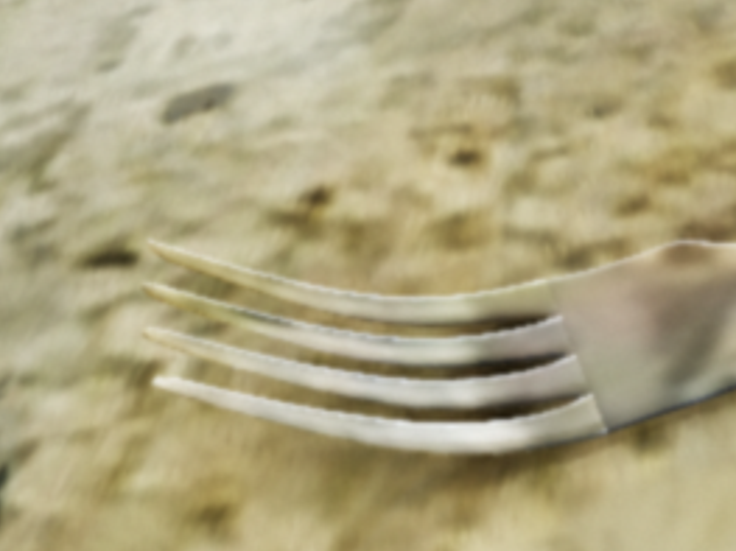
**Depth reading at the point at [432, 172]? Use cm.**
19

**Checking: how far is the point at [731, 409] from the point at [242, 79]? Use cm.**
11

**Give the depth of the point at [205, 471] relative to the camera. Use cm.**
16

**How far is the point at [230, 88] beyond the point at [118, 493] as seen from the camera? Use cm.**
6

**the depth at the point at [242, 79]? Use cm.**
22

